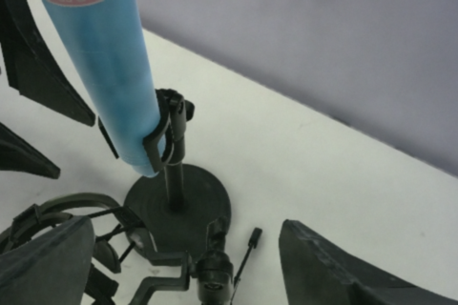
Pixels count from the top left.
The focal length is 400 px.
- In this wrist-cam shot, is the black microphone stand seen at (222, 283) right of the fingers? Return a boolean.
= True
- Still short of the point at (382, 16) after the jaws advance 20 cm straight ahead? Return a boolean.
= True
- how far do the fingers have to go forward to get to the black microphone stand seen at (222, 283)
In cm, please. Digits only.
= 1.0
- Give the depth of the point at (343, 176) relative to the camera. In cm, please. Digits only.
= 46.8
- quick check: the point at (343, 176) left or right of the tool tip
= right
